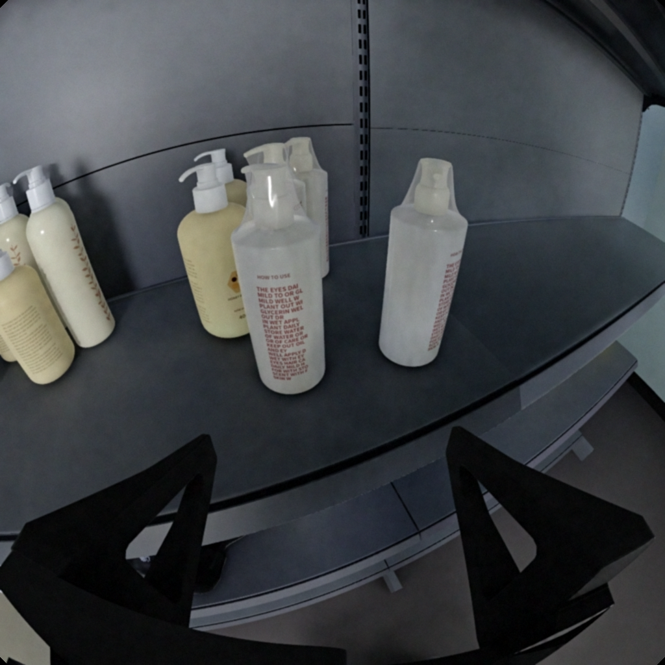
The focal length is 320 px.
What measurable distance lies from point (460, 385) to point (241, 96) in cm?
41.0

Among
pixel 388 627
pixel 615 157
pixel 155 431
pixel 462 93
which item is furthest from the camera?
pixel 388 627

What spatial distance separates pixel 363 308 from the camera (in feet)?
1.16

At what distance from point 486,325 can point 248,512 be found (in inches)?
11.79

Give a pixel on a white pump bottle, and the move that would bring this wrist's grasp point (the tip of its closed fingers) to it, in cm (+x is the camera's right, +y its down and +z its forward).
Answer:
(272, 205), offset (-3.4, -11.5, 6.2)

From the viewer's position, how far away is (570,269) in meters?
0.44

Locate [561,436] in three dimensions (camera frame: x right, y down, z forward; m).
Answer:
(0.659, 0.298, 0.725)

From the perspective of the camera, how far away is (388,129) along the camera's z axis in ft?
1.34

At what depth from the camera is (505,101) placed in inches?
17.05

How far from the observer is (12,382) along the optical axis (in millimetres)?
255

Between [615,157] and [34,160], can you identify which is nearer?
[34,160]

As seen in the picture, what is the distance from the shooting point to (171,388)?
0.26 m

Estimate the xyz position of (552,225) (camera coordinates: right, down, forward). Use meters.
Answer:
(0.539, -0.263, 0.623)

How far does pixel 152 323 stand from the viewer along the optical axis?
0.34 m

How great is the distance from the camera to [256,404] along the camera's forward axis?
0.831ft

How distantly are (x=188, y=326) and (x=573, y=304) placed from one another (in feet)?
1.65

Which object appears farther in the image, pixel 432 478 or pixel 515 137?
pixel 432 478

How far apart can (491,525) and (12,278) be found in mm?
393
